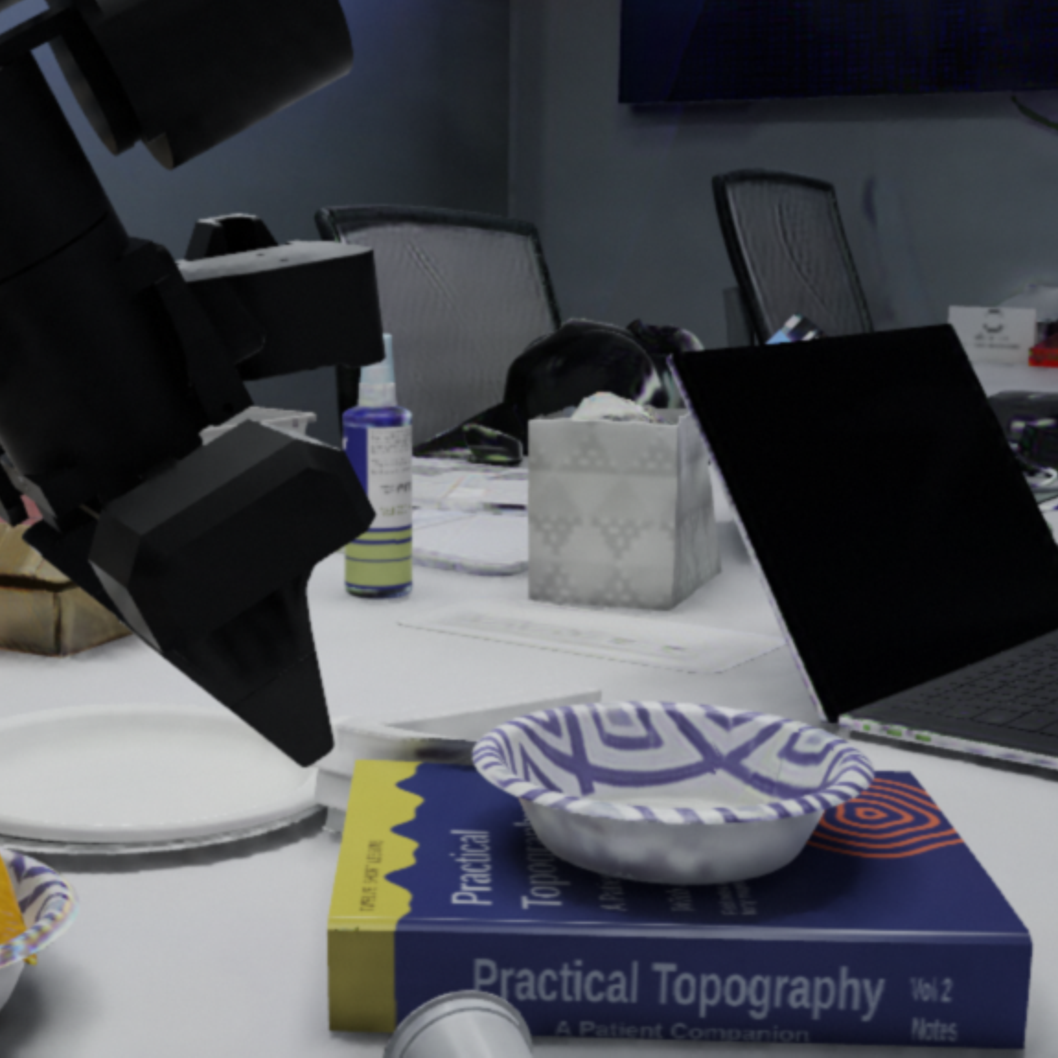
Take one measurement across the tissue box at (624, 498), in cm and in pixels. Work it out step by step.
Physical size ≈ 13.4 cm
Opposite edges: (624, 421), (624, 607)
Size in pixels = 607 - 421 = 186 px
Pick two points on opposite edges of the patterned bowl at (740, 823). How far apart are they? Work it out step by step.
Physical size ≈ 12.5 cm
Opposite edges: (491, 782), (842, 803)
Size in pixels = √((842 - 491)² + (803 - 782)²) = 352 px
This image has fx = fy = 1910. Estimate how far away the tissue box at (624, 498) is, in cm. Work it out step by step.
Distance = focal length × physical size / size in pixels = 1910 × 13.4 / 186 = 137.6 cm
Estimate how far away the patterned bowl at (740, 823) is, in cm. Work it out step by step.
Distance = focal length × physical size / size in pixels = 1910 × 12.5 / 352 = 67.8 cm
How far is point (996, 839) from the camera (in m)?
0.878
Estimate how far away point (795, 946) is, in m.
0.657
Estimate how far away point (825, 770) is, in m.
0.741
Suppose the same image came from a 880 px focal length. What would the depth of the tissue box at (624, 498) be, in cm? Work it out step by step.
Distance = focal length × physical size / size in pixels = 880 × 13.4 / 186 = 63.4 cm
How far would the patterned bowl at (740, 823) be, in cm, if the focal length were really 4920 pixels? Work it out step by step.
Distance = focal length × physical size / size in pixels = 4920 × 12.5 / 352 = 174.7 cm
